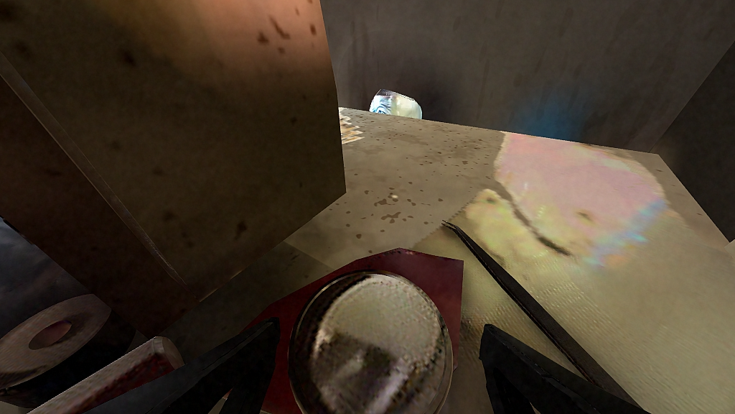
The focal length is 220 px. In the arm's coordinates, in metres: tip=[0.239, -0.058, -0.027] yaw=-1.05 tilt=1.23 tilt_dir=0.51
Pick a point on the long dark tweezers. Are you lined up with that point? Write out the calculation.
Long dark tweezers: pixel (552, 326)
Spot straight below the gripper: (375, 357)
Gap right in the image ≈ 0.086 m
Gap up in the image ≈ 0.017 m
Image right, in the arm's axes = (cos(yaw), sin(yaw)) = (cos(-1.05), sin(-1.05)) = (0.498, -0.867)
Image up, in the arm's axes = (-sin(yaw), cos(yaw)) = (0.867, 0.498)
Move = gap right · image right + gap up · image up = 0.086 · (0.498, -0.867) + 0.017 · (0.867, 0.498) = (0.058, -0.066) m
New position = tip + move = (0.239, -0.058) + (0.058, -0.066) = (0.297, -0.124) m
Length of the move = √(0.058² + (-0.066)²) = 0.088 m
Lined up (within 0.02 m)? 0.088 ≥ 0.02, so no
